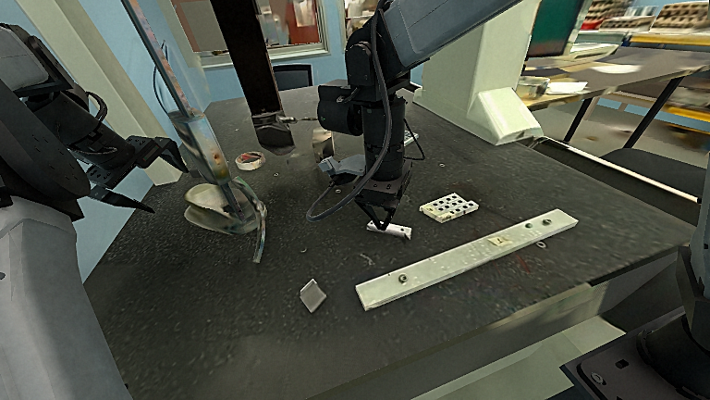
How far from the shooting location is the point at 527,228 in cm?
41.9

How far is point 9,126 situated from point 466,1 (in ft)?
1.050

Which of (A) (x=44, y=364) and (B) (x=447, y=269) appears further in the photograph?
(B) (x=447, y=269)

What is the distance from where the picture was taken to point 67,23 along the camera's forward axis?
449 millimetres

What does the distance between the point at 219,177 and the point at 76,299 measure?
26.2cm

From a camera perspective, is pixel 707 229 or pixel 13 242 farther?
pixel 707 229

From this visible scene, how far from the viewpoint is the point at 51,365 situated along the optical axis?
0.388ft

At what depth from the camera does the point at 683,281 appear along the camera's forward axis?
0.685 ft

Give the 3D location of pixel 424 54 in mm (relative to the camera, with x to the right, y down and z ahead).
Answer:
(65, -135, 213)

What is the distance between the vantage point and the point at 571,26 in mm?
1276

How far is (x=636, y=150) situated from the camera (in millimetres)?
1313

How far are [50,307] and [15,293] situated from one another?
17 millimetres

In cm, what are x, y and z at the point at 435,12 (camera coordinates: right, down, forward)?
(6.7, -15.5, 19.0)

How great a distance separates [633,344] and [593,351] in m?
0.042

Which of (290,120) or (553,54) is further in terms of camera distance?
(553,54)

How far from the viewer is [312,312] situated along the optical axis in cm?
33.8

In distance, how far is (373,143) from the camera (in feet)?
0.992
